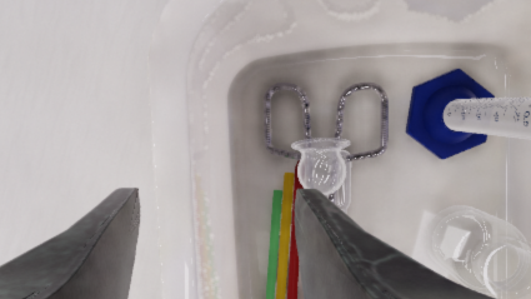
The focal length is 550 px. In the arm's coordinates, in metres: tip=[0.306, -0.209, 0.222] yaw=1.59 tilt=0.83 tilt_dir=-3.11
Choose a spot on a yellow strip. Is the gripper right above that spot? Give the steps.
Yellow strip: pixel (287, 185)
Going straight down, the gripper lands at: (229, 136)
Gap right in the picture: about 0.039 m
Gap up in the picture: about -0.033 m
Picture right, in the arm's axes = (cos(yaw), sin(yaw)) = (cos(1.59), sin(1.59)) = (-0.019, 1.000)
Picture up, in the arm's axes = (-sin(yaw), cos(yaw)) = (-1.000, -0.019)
Move = gap right * picture right + gap up * picture up = 0.039 * (-0.019, 1.000) + (-0.033) * (-1.000, -0.019) = (0.032, 0.040) m
Goal = tip + move = (0.306, -0.209) + (0.032, 0.040) = (0.338, -0.169) m
Distance to move = sqrt(0.032^2 + 0.040^2) = 0.051 m
Lined up (within 0.02 m)? 0.051 >= 0.02, so no
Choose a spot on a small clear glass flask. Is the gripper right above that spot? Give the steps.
Small clear glass flask: pixel (475, 240)
Going straight down, the gripper lands at: (229, 136)
Gap right in the picture: about 0.141 m
Gap up in the picture: about -0.057 m
Picture right, in the arm's axes = (cos(yaw), sin(yaw)) = (cos(1.59), sin(1.59)) = (-0.019, 1.000)
Picture up, in the arm's axes = (-sin(yaw), cos(yaw)) = (-1.000, -0.019)
Move = gap right * picture right + gap up * picture up = 0.141 * (-0.019, 1.000) + (-0.057) * (-1.000, -0.019) = (0.054, 0.142) m
Goal = tip + move = (0.306, -0.209) + (0.054, 0.142) = (0.360, -0.067) m
Distance to move = sqrt(0.054^2 + 0.142^2) = 0.152 m
Lined up (within 0.02 m)? 0.152 >= 0.02, so no
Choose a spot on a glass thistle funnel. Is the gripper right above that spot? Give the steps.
Glass thistle funnel: pixel (327, 170)
Going straight down, the gripper lands at: (229, 136)
Gap right in the picture: about 0.059 m
Gap up in the picture: about -0.018 m
Picture right, in the arm's axes = (cos(yaw), sin(yaw)) = (cos(1.59), sin(1.59)) = (-0.019, 1.000)
Picture up, in the arm's axes = (-sin(yaw), cos(yaw)) = (-1.000, -0.019)
Move = gap right * picture right + gap up * picture up = 0.059 * (-0.019, 1.000) + (-0.018) * (-1.000, -0.019) = (0.017, 0.059) m
Goal = tip + move = (0.306, -0.209) + (0.017, 0.059) = (0.323, -0.150) m
Distance to move = sqrt(0.017^2 + 0.059^2) = 0.061 m
Lined up (within 0.02 m)? 0.061 >= 0.02, so no
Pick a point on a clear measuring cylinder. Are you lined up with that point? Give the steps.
Clear measuring cylinder: pixel (465, 105)
Going straight down, the gripper lands at: (229, 136)
Gap right in the picture: about 0.134 m
Gap up in the picture: about 0.019 m
Picture right, in the arm's axes = (cos(yaw), sin(yaw)) = (cos(1.59), sin(1.59)) = (-0.019, 1.000)
Picture up, in the arm's axes = (-sin(yaw), cos(yaw)) = (-1.000, -0.019)
Move = gap right * picture right + gap up * picture up = 0.134 * (-0.019, 1.000) + 0.019 * (-1.000, -0.019) = (-0.022, 0.134) m
Goal = tip + move = (0.306, -0.209) + (-0.022, 0.134) = (0.284, -0.075) m
Distance to move = sqrt((-0.022)^2 + 0.134^2) = 0.136 m
Lined up (within 0.02 m)? 0.136 >= 0.02, so no
